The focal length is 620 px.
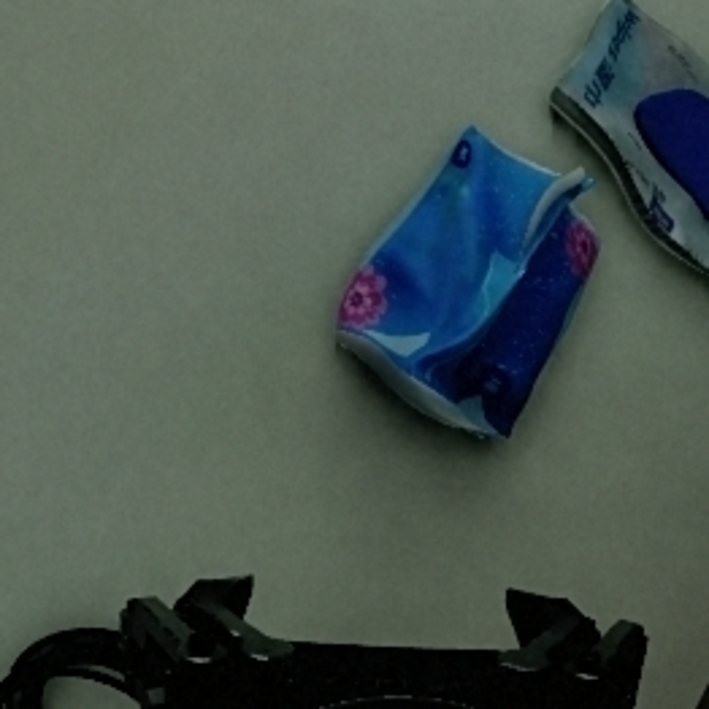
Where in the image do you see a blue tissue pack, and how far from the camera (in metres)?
[464, 315], 0.265 metres

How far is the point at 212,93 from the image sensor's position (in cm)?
29.4

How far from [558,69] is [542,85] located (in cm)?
1.9

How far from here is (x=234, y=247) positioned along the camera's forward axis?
29.6cm

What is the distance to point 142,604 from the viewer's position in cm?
13.0

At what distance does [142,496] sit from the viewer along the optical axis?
285mm

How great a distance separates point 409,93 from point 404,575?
0.851ft

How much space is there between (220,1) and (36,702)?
388 millimetres

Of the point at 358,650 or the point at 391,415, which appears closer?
the point at 358,650

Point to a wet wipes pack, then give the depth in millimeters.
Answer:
(680, 117), 334 millimeters

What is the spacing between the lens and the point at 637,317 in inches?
13.50

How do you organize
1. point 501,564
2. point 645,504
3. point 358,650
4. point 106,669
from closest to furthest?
point 358,650, point 106,669, point 501,564, point 645,504

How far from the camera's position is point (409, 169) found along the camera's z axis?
1.032 ft

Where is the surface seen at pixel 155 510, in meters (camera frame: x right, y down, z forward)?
(-0.099, 0.074, 0.286)

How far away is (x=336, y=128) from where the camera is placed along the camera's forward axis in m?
0.307

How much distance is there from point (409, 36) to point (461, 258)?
14.3 cm

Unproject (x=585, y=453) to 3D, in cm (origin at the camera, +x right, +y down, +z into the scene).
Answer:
(13.4, 5.3, 33.5)

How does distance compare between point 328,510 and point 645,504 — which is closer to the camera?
point 328,510

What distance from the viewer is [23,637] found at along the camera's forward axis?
269mm
